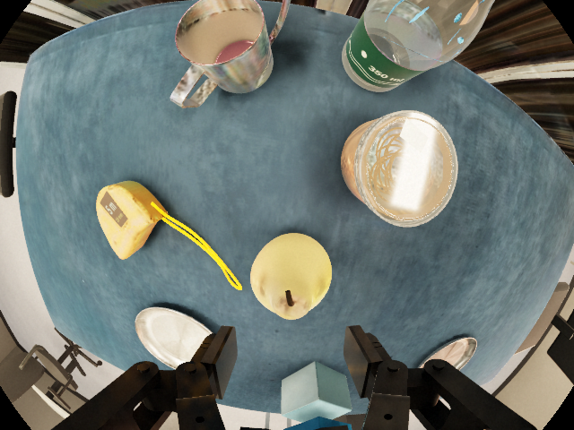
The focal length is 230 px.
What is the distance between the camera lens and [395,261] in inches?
8.90

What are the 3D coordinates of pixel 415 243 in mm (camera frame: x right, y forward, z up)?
(139, 220, -30)

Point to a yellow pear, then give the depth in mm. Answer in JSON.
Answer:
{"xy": [284, 279], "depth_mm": 150}

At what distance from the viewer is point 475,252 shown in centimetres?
22.4

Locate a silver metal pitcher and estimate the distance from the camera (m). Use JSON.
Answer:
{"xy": [219, 28], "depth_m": 0.133}

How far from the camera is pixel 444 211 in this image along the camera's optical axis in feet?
0.688

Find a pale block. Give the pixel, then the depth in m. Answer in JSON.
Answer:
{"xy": [328, 399], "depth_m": 0.218}

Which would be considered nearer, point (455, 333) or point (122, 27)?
point (122, 27)

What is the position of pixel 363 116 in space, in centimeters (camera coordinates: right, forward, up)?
(6.9, 18.6, 8.8)

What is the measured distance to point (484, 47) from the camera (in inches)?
10.71

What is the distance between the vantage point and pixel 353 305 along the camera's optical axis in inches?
9.57

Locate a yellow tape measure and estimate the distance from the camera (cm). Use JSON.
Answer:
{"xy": [129, 229], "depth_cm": 18.6}

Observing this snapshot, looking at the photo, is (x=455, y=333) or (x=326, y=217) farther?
(x=455, y=333)

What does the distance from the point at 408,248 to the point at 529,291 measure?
367 millimetres

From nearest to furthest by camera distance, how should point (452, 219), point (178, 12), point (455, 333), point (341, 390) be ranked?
point (178, 12) → point (452, 219) → point (341, 390) → point (455, 333)

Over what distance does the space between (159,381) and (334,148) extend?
20.2 cm

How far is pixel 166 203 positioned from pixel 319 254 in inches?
6.20

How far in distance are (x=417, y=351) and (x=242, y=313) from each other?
274mm

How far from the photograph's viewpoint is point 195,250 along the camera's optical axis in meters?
0.225

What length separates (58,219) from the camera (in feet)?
0.719

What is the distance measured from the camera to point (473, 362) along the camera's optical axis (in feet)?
0.986
